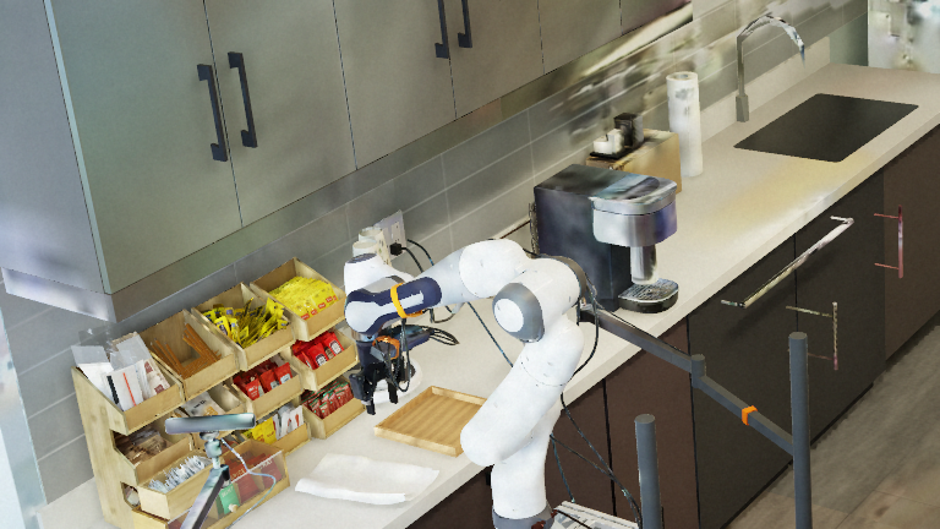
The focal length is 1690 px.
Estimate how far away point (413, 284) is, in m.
3.36
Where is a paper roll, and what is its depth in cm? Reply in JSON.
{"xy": [683, 124], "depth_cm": 529.4}
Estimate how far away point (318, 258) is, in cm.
424.6
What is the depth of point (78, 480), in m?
3.74
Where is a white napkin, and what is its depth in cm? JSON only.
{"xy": [405, 481], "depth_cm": 379.5}
